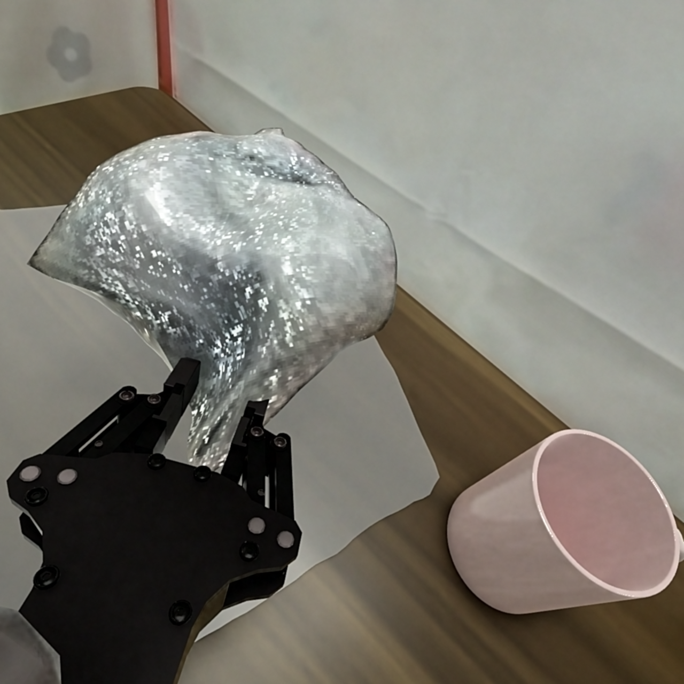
Do you think the pink mug at (580, 483) or the spot at pixel (154, 281) is closer to the camera?
Answer: spot at pixel (154, 281)
How long would a straight line from the pink mug at (580, 483) to the spot at pixel (178, 259) be (millimeters)? Number only.
Answer: 262
how much further is the spot at pixel (527, 419) than the spot at pixel (208, 490) from the cam
I need it in millimeters. Number only.
Answer: 217
